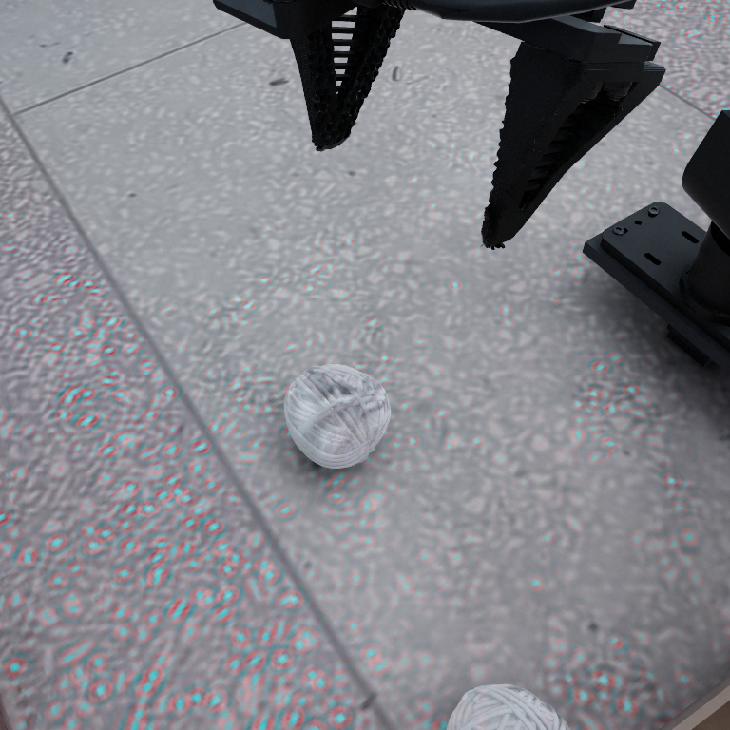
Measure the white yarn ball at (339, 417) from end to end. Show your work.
Actual span ≈ 7.5 cm
Endpoints: (287, 391), (381, 438)
Span in the image = √((381 − 287)² + (438 − 391)²) = 105 px
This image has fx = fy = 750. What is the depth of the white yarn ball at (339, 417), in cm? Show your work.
Depth = focal length × actual span ÷ span in the image = 750 × 7.5 ÷ 105 = 53.6 cm
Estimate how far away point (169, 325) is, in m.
0.650
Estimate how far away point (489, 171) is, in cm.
74.0
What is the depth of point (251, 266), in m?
0.685
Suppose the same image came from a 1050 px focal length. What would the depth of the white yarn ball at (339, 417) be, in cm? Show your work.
Depth = focal length × actual span ÷ span in the image = 1050 × 7.5 ÷ 105 = 75.0 cm
